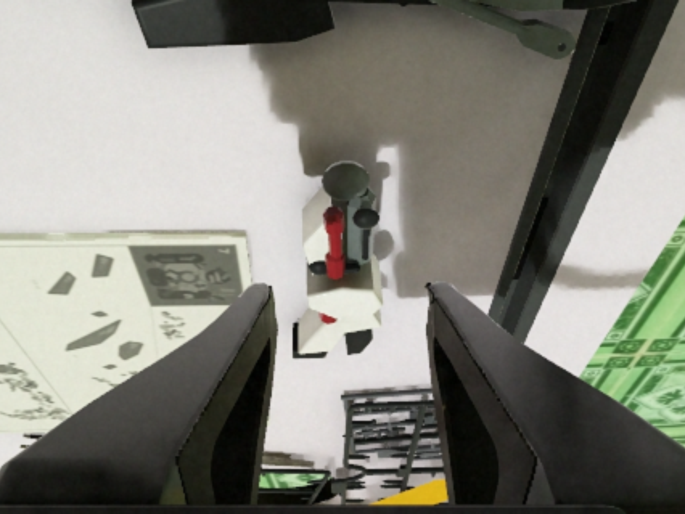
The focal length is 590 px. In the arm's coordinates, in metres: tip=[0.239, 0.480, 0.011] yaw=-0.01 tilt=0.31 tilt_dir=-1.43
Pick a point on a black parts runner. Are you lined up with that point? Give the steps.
Black parts runner: at (354, 482)
Going straight down, the gripper lands at: (345, 205)
Error right in the image ~ 0.004 m
Error up in the image ~ -0.244 m
Image right, in the arm's axes = (cos(yaw), sin(yaw)) = (cos(-0.01), sin(-0.01)) = (1.000, -0.010)
Image up, in the arm's axes = (-sin(yaw), cos(yaw)) = (0.010, 1.000)
Move = error right * image right + error up * image up = 0.004 * (1.000, -0.010) + (-0.244) * (0.010, 1.000) = (0.002, -0.244) m
New position = tip + move = (0.239, 0.480) + (0.002, -0.244) = (0.241, 0.236) m
Distance to move = sqrt(0.002**2 + (-0.244)**2) = 0.244 m
Lined up (within 0.02 m)? 0.244 >= 0.02, so no
